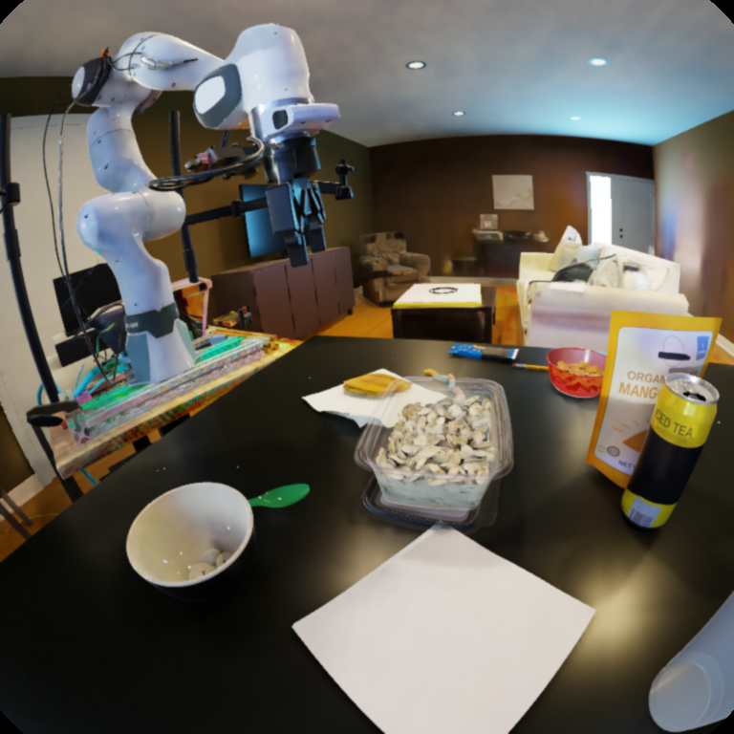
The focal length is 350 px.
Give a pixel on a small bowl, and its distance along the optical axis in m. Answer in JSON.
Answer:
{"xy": [220, 510], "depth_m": 0.281}

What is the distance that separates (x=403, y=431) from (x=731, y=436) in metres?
0.502

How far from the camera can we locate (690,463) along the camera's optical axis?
18.6 centimetres

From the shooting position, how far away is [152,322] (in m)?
0.578

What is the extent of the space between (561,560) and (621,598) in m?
0.067

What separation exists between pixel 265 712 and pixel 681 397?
1.210 feet

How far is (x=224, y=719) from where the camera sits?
0.130 m

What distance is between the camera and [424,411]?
15.98 inches

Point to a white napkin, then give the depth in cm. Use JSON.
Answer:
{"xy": [443, 616], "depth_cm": 20.6}

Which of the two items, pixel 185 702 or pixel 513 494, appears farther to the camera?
pixel 513 494

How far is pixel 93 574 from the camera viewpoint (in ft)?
0.748

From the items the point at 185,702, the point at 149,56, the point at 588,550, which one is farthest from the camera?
the point at 149,56

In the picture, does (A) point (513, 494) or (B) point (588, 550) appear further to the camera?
(A) point (513, 494)

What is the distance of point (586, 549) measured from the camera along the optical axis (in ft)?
0.771

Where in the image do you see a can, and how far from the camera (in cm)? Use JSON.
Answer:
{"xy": [675, 464], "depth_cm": 19.3}

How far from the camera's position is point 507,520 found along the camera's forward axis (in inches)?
11.34

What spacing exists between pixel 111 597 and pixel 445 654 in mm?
295

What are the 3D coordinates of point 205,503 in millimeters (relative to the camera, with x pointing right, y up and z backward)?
(-150, -127, -281)

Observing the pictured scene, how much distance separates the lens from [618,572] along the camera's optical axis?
0.202 metres

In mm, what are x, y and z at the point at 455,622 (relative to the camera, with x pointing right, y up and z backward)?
(65, -187, -200)
